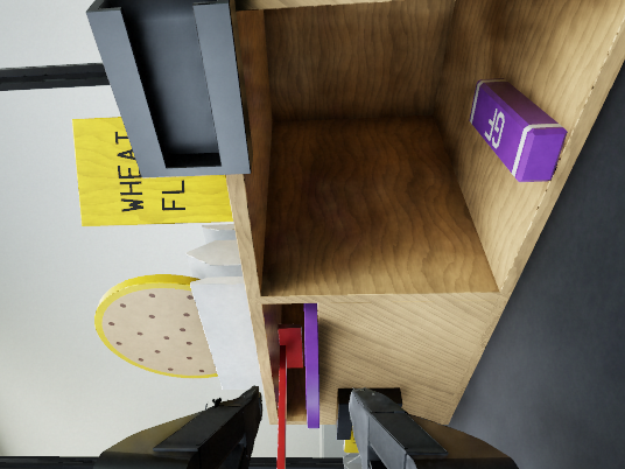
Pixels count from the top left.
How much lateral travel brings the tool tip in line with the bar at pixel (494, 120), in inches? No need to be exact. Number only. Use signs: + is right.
+3
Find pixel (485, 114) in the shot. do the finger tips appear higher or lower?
lower
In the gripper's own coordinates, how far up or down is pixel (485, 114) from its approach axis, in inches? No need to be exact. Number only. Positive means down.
-4
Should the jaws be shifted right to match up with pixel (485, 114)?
yes
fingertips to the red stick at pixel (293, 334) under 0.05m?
no
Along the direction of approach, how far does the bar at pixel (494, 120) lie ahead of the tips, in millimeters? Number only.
67
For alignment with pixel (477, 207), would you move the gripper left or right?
right
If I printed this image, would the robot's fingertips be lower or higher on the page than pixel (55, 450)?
higher
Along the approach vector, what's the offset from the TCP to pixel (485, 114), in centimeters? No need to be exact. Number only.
8
